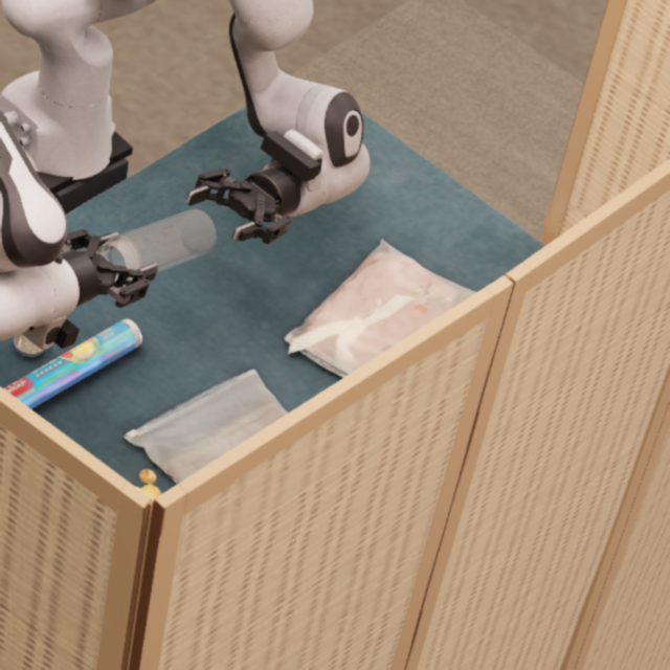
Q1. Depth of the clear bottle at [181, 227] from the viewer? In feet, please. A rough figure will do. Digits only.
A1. 12

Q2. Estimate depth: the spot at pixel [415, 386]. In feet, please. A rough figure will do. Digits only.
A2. 9

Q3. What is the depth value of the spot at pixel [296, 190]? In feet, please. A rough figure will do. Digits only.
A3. 13

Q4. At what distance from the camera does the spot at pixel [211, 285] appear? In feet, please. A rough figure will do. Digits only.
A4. 14

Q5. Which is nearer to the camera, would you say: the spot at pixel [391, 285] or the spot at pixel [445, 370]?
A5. spot at pixel [445, 370]

